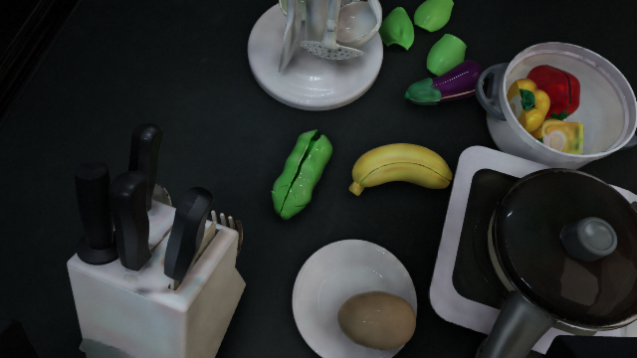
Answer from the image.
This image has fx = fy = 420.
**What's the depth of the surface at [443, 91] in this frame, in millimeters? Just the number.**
399

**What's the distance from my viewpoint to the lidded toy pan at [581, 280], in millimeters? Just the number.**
284

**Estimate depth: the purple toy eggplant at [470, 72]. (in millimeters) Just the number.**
396

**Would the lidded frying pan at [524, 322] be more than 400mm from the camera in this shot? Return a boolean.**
False

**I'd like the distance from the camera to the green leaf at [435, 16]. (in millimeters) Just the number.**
447

